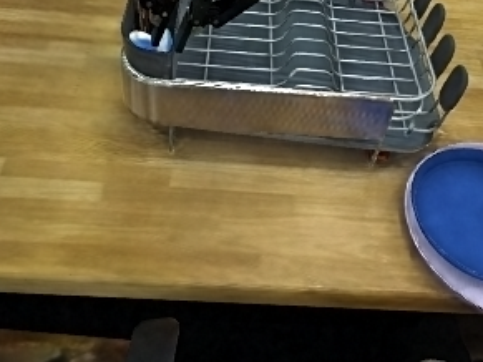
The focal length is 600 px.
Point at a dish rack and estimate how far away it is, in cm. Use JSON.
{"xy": [372, 83], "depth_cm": 82.7}
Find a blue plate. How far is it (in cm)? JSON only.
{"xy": [480, 188], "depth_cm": 73.8}
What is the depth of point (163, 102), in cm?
65.6
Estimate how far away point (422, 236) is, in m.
0.679
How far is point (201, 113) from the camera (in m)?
0.669
